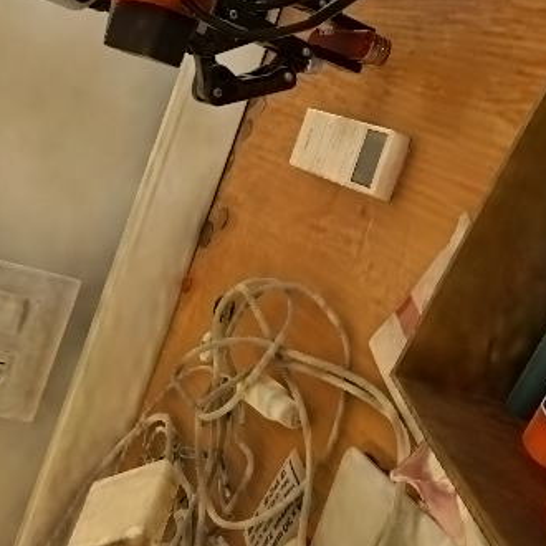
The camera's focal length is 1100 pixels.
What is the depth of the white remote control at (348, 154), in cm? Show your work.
Real size ~ 4.1 cm
Opposite edges: (339, 183), (360, 122)
Size in pixels = sqrt((360 - 339)**2 + (183 - 122)**2) = 65 px
Depth = focal length * real size / size in pixels = 1100 * 4.1 / 65 = 69.4 cm
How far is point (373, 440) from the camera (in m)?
0.618
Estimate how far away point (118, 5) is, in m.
0.546
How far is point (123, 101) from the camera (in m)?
0.888
